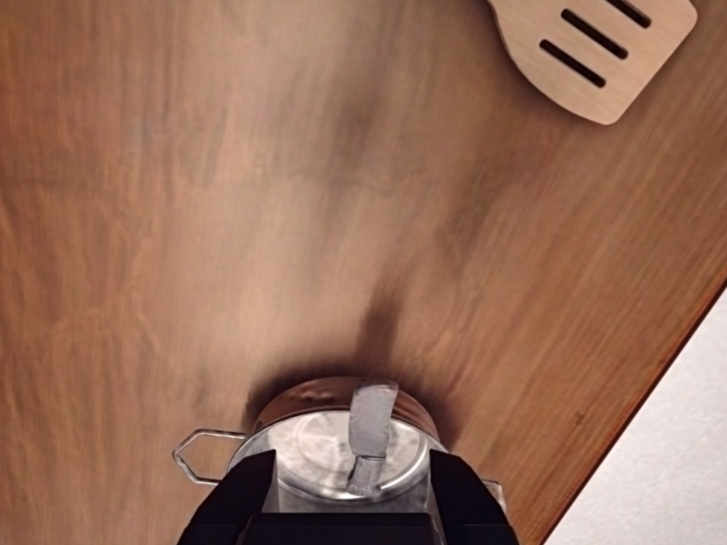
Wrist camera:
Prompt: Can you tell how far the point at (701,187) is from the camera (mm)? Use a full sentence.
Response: Seen from the camera, the point at (701,187) lies at a depth of 200 millimeters.

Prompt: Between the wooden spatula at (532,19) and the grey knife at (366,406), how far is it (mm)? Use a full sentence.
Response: The distance from the grey knife at (366,406) to the wooden spatula at (532,19) is 134 millimeters.

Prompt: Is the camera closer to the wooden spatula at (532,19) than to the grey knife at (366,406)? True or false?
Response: True.

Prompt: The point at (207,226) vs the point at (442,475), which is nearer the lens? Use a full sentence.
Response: Between the point at (442,475) and the point at (207,226), the nearer to the camera turns out to be the point at (442,475).

